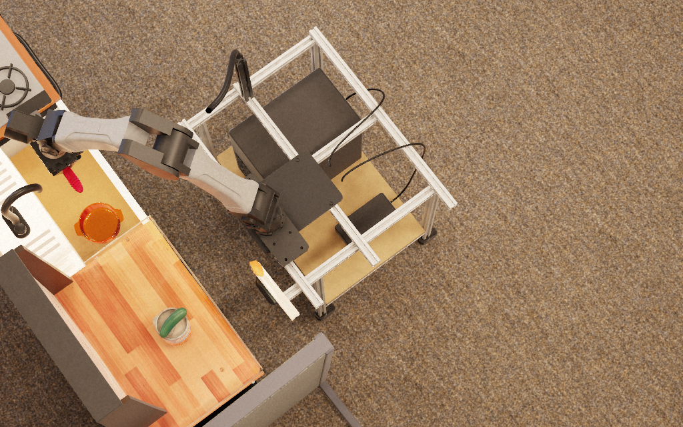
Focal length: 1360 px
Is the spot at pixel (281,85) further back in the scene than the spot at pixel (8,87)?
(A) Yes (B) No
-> A
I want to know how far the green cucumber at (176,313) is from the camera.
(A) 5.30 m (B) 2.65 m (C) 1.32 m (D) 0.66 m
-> B
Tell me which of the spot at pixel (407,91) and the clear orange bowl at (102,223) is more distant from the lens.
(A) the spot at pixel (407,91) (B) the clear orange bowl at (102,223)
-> A
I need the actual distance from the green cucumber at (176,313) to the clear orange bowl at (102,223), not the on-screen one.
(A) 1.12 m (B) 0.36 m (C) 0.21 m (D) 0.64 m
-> B
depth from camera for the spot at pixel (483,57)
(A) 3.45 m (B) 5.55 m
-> A
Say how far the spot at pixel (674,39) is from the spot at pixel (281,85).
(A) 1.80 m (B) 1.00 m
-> B
